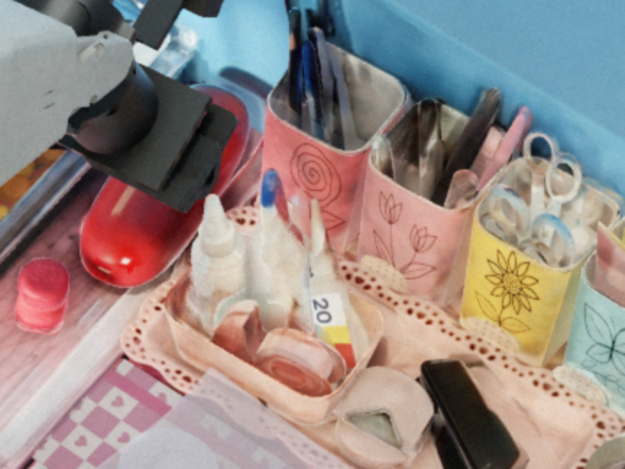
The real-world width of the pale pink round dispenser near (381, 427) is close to 0.06 meters.
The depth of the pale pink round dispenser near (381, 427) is 1.43 meters.
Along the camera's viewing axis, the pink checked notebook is 1.43 meters out.
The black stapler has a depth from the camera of 1.40 meters.
